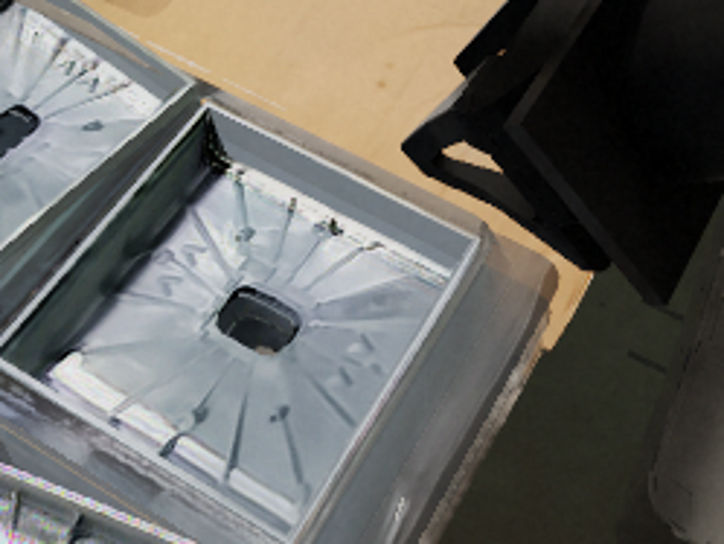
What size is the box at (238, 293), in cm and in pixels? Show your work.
Real span: about 13.4 cm
Opposite edges: (138, 456), (322, 158)
Span in the image = sqrt((322 - 138)^2 + (456 - 158)^2) = 350 px
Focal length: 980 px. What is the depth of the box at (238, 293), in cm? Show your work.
Distance from the camera = focal length * real span / span in the image = 980 * 13.4 / 350 = 37.5 cm
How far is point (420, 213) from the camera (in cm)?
38.7
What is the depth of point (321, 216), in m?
0.413
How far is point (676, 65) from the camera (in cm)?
22.2
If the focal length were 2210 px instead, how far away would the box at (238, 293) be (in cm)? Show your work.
Distance from the camera = focal length * real span / span in the image = 2210 * 13.4 / 350 = 84.6 cm
